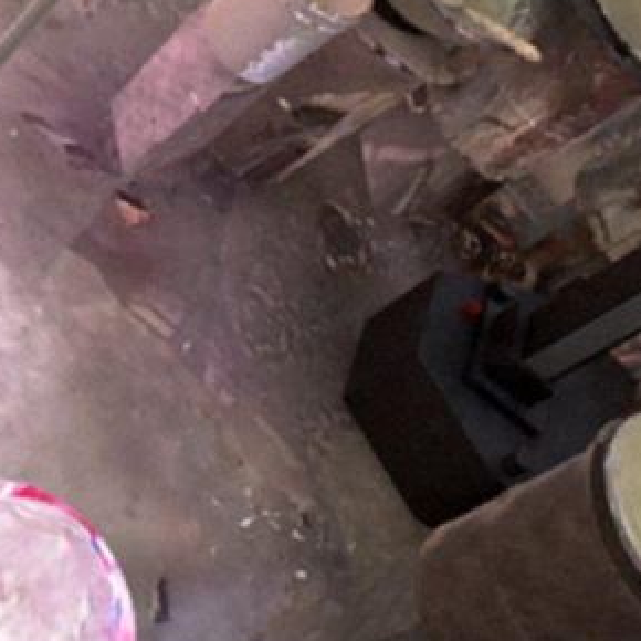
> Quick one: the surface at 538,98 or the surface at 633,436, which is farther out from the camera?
surface at 538,98
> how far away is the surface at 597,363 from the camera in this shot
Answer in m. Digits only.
3.48
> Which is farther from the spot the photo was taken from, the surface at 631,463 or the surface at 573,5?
surface at 573,5
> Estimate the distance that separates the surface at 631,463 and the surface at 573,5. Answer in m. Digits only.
1.14
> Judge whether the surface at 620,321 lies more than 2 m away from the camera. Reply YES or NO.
YES
